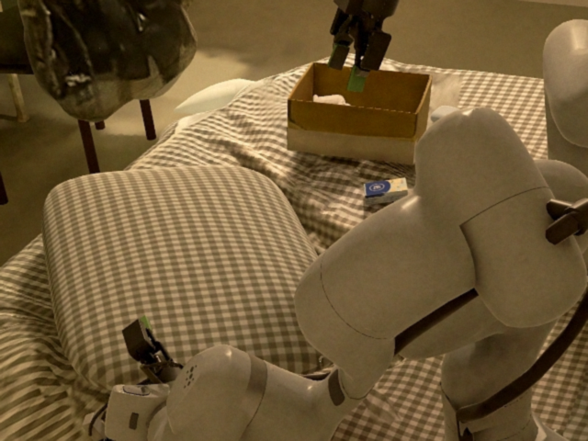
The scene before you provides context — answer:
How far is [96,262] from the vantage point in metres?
2.116

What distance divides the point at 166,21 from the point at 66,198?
1315 mm

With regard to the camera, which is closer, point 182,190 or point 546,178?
point 546,178

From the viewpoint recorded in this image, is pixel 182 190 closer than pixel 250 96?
Yes

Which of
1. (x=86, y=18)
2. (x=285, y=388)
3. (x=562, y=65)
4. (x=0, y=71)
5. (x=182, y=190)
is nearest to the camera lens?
(x=285, y=388)

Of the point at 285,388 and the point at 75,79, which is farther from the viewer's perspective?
the point at 75,79

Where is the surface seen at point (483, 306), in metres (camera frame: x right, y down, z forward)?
(0.209, 0.095, 1.578)

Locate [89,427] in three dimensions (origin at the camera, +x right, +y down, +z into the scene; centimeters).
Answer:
(-24.4, 24.7, 170.8)

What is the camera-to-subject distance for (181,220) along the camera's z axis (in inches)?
86.54

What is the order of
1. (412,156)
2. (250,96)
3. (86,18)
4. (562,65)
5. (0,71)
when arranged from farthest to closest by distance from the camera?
(0,71)
(86,18)
(250,96)
(412,156)
(562,65)

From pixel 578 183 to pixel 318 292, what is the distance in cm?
28.6

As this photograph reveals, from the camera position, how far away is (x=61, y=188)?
2.393m

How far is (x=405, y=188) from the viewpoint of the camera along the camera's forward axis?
2.353 m

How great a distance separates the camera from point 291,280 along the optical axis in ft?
6.813

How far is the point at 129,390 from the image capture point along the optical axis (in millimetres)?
1656

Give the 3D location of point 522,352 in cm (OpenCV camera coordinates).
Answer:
(27.3, 15.7, 171.0)

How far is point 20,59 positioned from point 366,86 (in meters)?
1.358

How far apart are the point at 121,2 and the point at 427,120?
1.081 m

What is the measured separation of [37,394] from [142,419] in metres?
0.447

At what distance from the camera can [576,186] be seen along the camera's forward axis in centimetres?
143.0

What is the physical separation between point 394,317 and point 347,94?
131.8 centimetres

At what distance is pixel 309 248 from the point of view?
7.294 feet

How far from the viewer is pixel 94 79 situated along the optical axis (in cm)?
346.9
